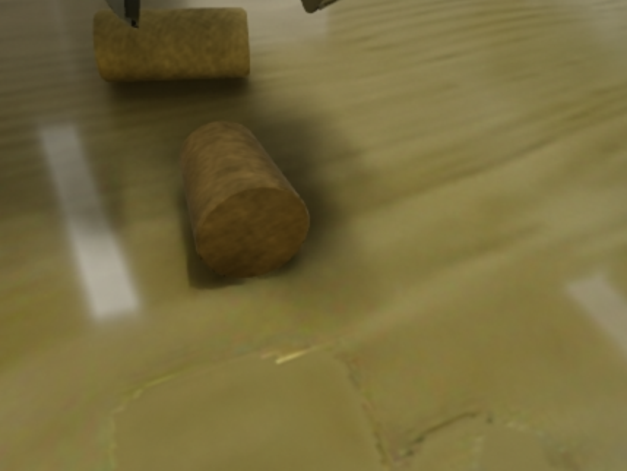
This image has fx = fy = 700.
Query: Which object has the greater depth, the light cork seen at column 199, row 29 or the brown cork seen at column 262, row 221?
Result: the light cork
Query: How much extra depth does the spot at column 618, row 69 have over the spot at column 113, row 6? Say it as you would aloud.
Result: ninety-eight millimetres
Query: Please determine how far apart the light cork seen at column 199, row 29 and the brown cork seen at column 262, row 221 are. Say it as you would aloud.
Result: seventy-four millimetres
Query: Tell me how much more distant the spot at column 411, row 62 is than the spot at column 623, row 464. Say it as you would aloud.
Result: ninety-six millimetres
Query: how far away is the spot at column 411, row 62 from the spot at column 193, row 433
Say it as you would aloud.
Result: one hundred thirty-five millimetres
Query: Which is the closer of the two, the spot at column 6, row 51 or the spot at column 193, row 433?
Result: the spot at column 193, row 433
